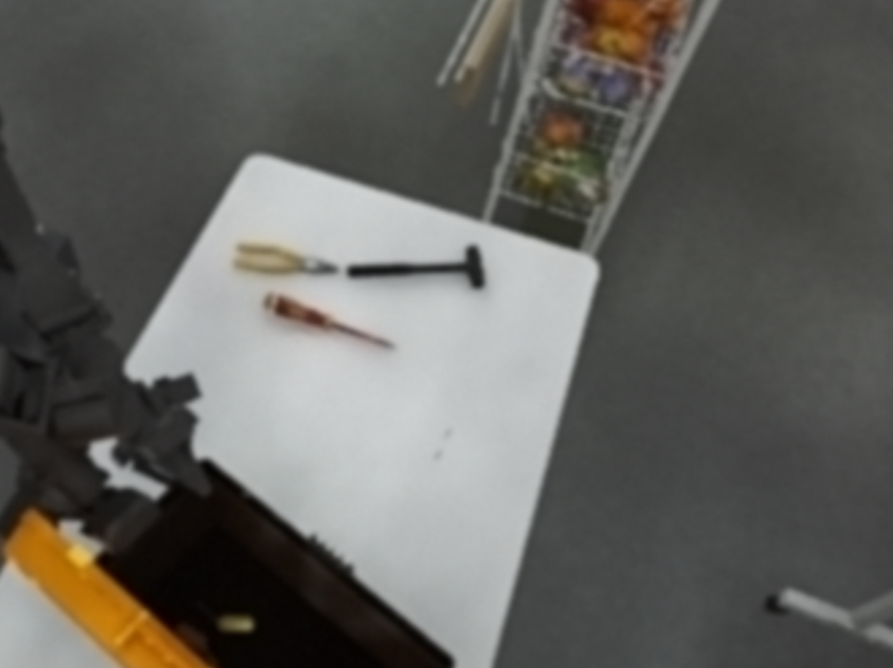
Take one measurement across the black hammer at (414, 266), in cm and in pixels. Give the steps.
Physical size ≈ 20.5 cm
Edges: (346, 266), (481, 266)
Apparent size = 481 - 346 = 135 px
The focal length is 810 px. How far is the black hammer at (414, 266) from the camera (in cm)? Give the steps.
Distance from the camera = focal length × physical size / apparent size = 810 × 20.5 / 135 = 123.0 cm
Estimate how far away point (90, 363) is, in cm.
79.8
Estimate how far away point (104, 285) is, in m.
2.149
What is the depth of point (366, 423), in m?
1.128
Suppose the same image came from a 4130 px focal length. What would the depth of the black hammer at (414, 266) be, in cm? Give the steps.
Distance from the camera = focal length × physical size / apparent size = 4130 × 20.5 / 135 = 627.1 cm
